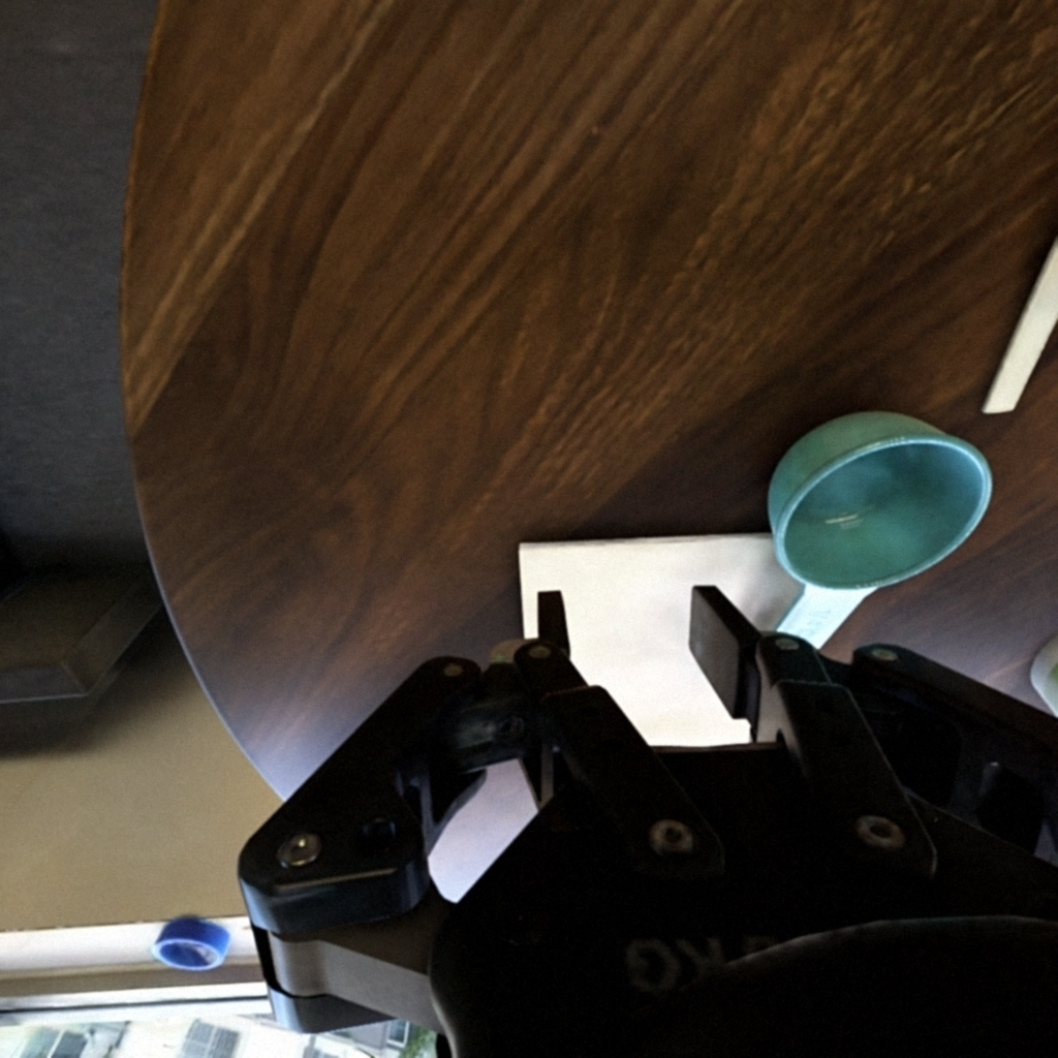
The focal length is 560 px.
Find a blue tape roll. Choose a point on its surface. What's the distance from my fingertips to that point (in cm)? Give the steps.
Where the fingertips would meet: at (624, 617), depth ~ 17.1 cm
Blue tape roll: at (212, 932), depth ~ 78.7 cm
Forward = object depth - fingertip depth = 78.7 - 17.1 = 61.6 cm
Right of the fingertips ~ -47.1 cm
Down from the fingertips ~ 53.6 cm
Total distance = sqrt(forward**2 + right**2 + down**2) = sqrt(61.6**2 + (-47.1)**2 + 53.6**2) = 94.3 cm
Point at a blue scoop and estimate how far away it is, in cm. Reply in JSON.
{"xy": [900, 474], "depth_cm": 19.7}
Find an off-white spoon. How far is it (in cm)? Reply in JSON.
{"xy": [1010, 380], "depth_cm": 18.2}
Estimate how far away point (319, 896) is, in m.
0.07
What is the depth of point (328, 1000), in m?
0.07
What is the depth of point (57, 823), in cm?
94.3
